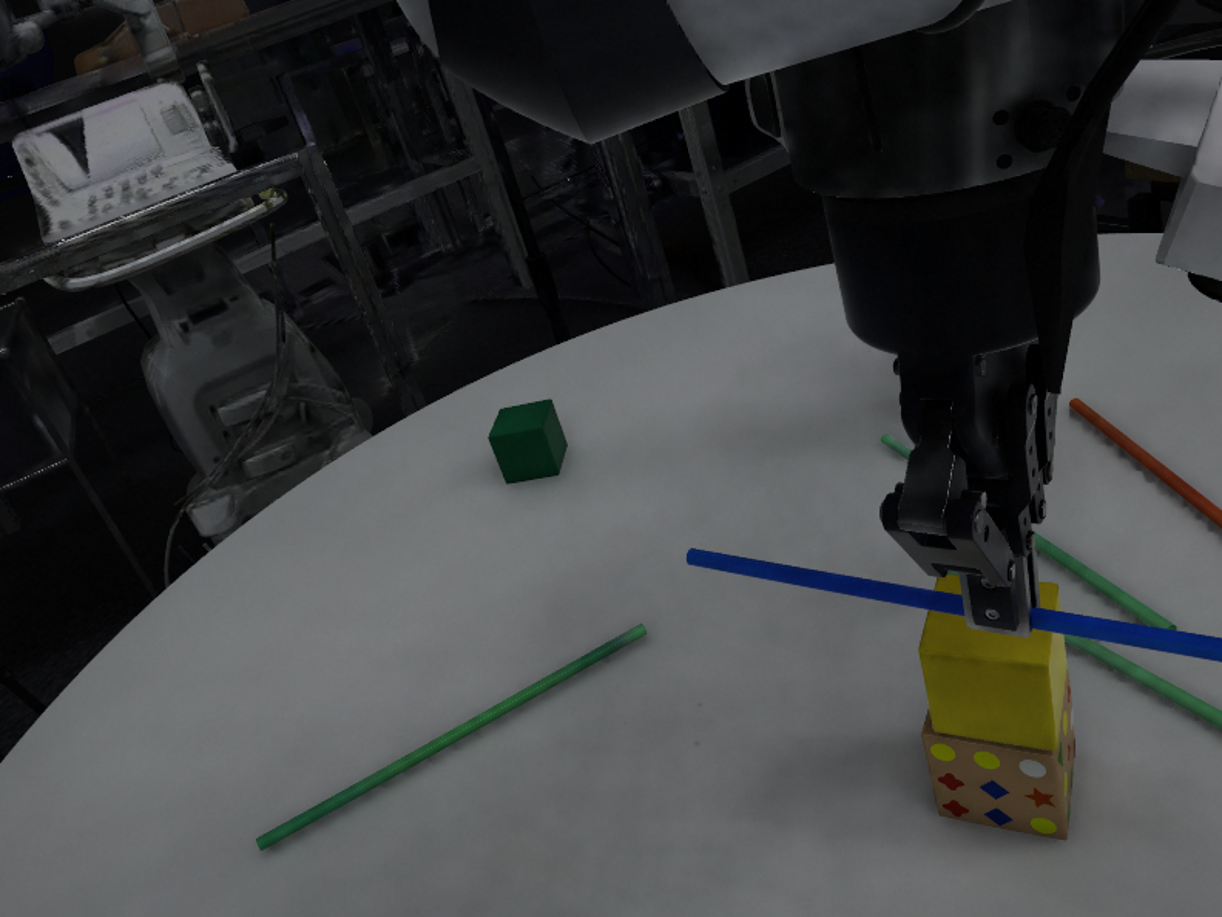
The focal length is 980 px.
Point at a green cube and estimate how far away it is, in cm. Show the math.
Pixel: (531, 450)
Edges: (520, 404), (535, 479)
Apparent size = √((535 − 520)² + (479 − 404)²) = 76 px
Actual size ≈ 6.7 cm
Distance from the camera = focal length × actual size / apparent size = 980 × 6.7 / 76 = 86.4 cm
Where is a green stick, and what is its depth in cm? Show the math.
Pixel: (570, 670)
Edges: (257, 845), (644, 629)
Apparent size = √((644 − 257)² + (845 − 629)²) = 443 px
Actual size ≈ 25.8 cm
Distance from the camera = focal length × actual size / apparent size = 980 × 25.8 / 443 = 57.1 cm
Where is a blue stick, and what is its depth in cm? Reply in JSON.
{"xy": [1116, 632], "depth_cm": 33.2}
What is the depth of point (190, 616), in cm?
81.0
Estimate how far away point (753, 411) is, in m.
0.825
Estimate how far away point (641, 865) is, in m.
0.479
